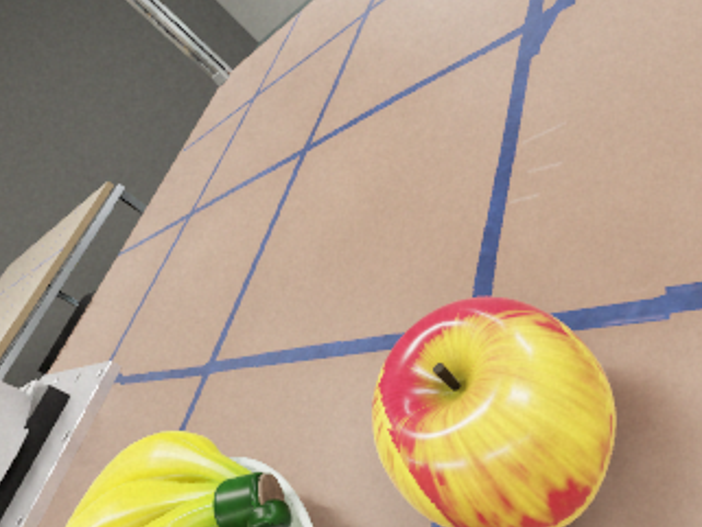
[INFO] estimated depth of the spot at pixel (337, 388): 29.9 cm.
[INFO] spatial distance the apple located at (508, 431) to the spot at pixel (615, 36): 25.9 cm.
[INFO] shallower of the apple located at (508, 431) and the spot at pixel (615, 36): The apple located at (508, 431).
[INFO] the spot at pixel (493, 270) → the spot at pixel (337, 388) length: 10.5 cm.
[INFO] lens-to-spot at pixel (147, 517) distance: 22.4 cm.
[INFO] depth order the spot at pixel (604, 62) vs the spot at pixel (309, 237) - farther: The spot at pixel (309, 237).
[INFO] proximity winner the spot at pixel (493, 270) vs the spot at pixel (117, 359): The spot at pixel (493, 270).
